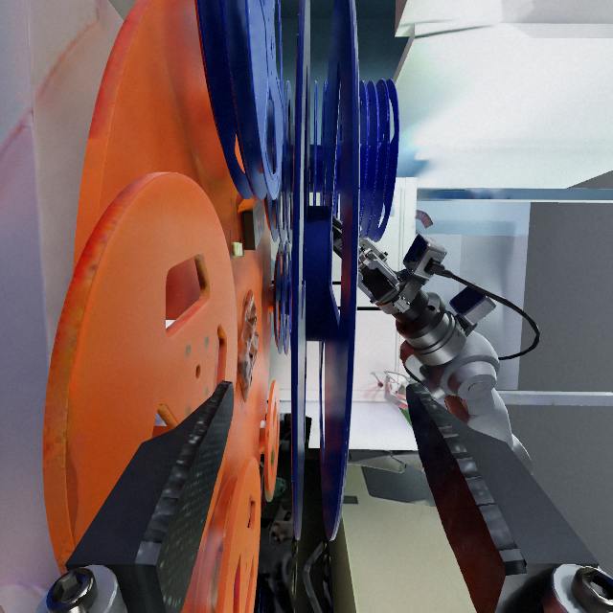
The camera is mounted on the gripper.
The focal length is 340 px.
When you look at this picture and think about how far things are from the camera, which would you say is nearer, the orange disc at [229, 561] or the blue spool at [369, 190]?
The orange disc is nearer.
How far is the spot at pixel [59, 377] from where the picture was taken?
Estimated at 11.9cm.
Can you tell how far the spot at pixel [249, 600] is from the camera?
Roughly 50.9cm from the viewpoint.
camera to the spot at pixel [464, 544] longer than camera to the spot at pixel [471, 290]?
no
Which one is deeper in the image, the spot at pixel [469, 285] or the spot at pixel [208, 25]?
It would be the spot at pixel [469, 285].
